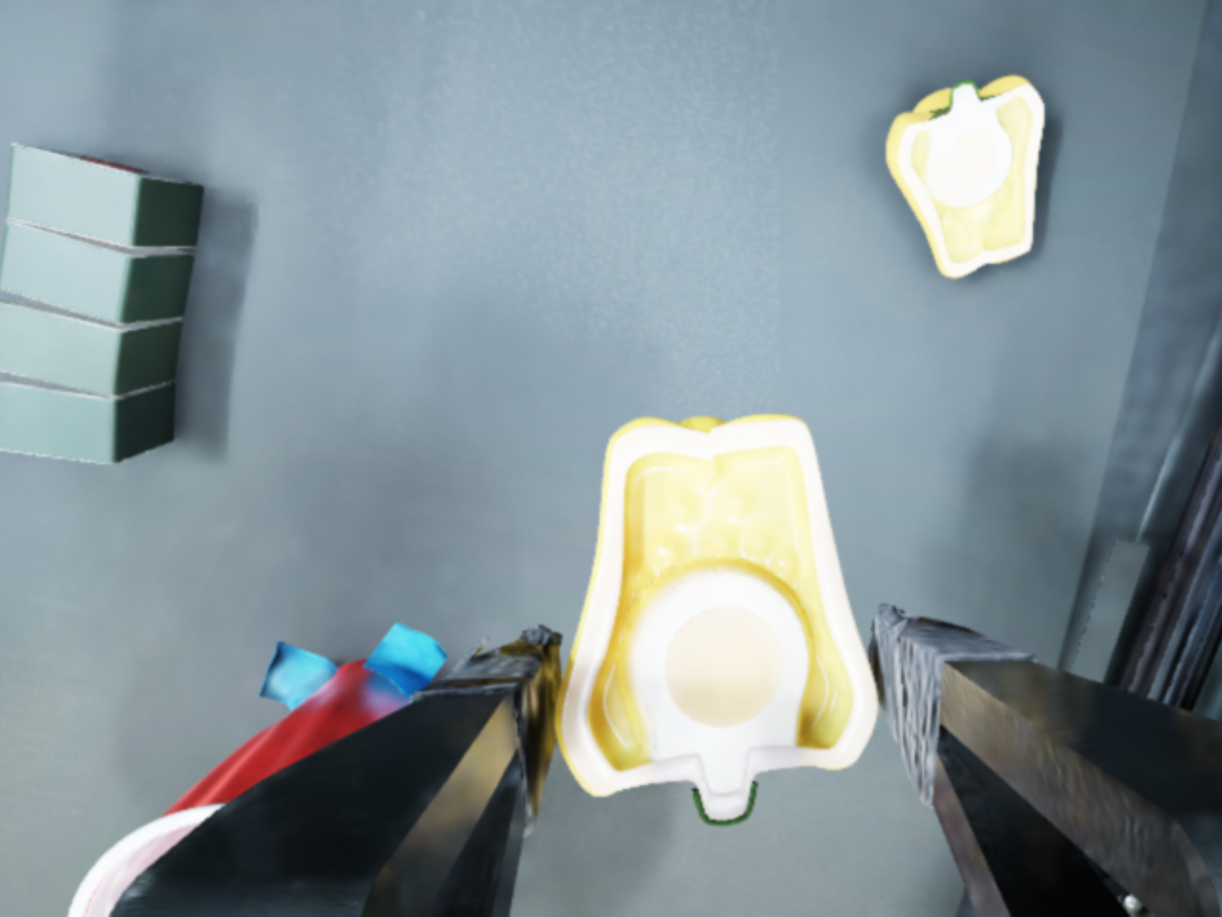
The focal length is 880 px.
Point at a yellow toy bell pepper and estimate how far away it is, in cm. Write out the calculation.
Pixel: (997, 134)
Edges: (946, 88), (1014, 257)
Apparent size = sqrt((1014 - 946)**2 + (257 - 88)**2) = 182 px
Physical size ~ 5.9 cm
Depth = focal length * physical size / apparent size = 880 * 5.9 / 182 = 28.5 cm
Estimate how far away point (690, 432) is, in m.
0.130
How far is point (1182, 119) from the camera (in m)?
0.304
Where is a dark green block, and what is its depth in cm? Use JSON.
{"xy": [25, 426], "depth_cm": 27.4}
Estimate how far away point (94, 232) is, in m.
0.261
